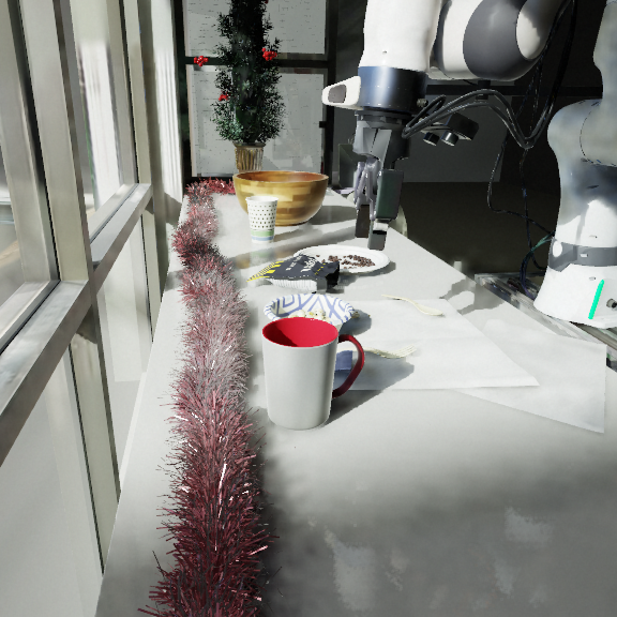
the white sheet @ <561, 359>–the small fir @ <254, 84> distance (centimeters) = 152.7
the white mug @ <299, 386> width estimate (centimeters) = 12.0
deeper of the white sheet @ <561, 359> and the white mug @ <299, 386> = white sheet
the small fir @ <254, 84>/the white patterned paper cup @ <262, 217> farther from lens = small fir
